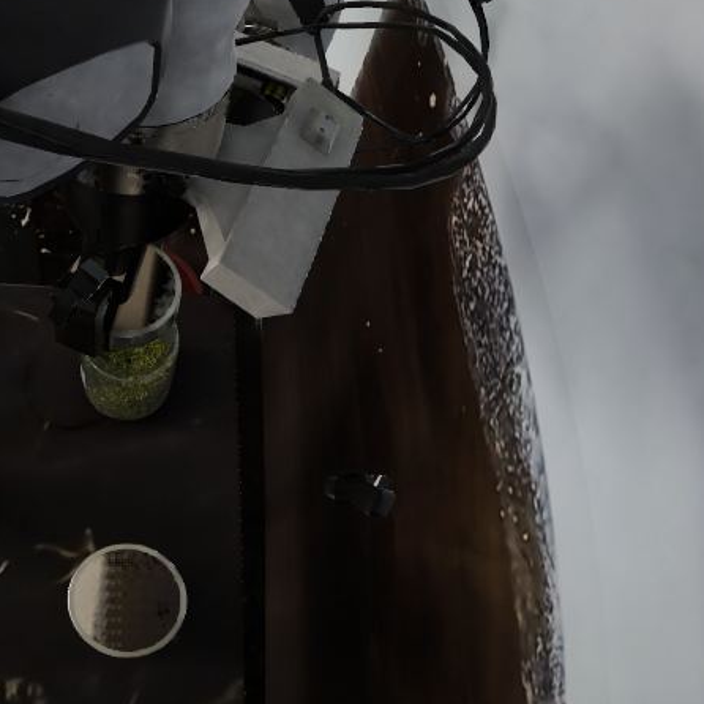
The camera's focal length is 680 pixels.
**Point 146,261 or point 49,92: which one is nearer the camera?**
point 49,92

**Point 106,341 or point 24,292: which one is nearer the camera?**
point 106,341

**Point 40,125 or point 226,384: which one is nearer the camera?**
point 40,125

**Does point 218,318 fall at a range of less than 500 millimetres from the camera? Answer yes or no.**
no

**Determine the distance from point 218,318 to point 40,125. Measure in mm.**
520 millimetres

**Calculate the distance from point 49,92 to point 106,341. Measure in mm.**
275 millimetres

